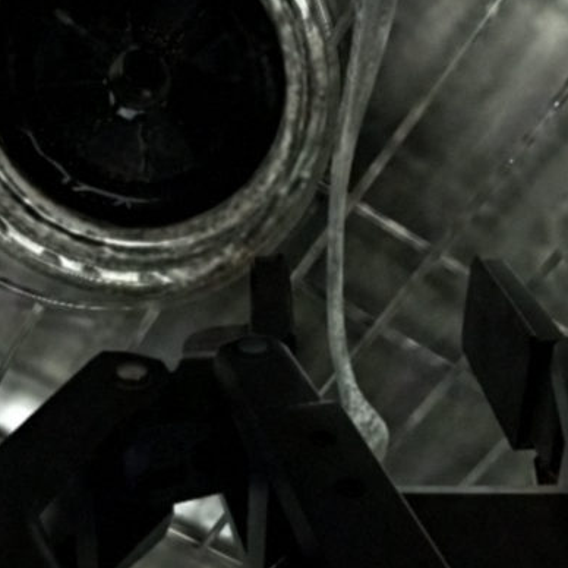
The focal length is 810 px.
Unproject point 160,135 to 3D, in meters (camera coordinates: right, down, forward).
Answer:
(-0.038, -0.045, 0.243)

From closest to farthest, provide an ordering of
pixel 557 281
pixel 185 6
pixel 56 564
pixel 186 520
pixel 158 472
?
pixel 56 564, pixel 158 472, pixel 185 6, pixel 557 281, pixel 186 520

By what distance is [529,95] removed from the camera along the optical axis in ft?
0.73

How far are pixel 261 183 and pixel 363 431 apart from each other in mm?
76

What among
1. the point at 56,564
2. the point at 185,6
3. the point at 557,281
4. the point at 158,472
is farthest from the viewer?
the point at 557,281

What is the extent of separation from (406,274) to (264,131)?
0.199 feet

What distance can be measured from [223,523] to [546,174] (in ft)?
0.47

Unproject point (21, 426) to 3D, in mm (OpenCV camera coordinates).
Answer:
(-34, 18, 104)

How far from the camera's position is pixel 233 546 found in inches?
10.79

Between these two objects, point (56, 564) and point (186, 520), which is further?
point (186, 520)

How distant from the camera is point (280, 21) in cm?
21.6

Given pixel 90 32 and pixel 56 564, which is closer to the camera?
pixel 56 564

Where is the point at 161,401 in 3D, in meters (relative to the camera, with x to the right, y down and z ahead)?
(-0.017, 0.017, 0.116)

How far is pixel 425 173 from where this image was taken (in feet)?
0.76

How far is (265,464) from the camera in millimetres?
100

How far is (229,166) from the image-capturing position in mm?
241

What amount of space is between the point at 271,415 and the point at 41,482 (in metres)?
0.03

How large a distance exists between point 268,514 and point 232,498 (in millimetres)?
26

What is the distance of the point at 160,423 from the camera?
11.7 centimetres

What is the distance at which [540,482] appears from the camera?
13.3 cm

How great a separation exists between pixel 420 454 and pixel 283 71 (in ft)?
0.44

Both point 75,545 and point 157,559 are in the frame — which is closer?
point 75,545

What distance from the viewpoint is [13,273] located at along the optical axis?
241 mm
